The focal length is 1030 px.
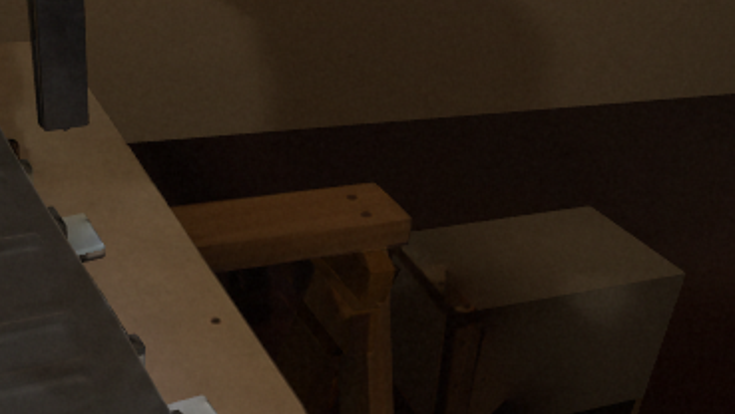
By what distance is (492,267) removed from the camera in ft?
5.482

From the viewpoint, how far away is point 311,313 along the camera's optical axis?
0.944 metres

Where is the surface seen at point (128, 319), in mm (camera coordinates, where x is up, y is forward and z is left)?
(-73, 652, 155)

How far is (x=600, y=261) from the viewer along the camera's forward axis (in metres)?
1.737

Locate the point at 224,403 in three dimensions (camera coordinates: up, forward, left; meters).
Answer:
(-0.115, 0.592, 0.084)

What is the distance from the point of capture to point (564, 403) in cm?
175.6

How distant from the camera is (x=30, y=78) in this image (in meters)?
0.993

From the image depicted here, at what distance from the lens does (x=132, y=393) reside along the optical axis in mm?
376

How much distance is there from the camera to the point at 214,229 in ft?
2.661

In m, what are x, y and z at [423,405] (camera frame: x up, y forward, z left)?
(-0.328, 1.712, -0.090)

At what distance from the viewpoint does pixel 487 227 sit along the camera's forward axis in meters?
1.793

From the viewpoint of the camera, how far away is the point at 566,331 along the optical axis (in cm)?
167.0
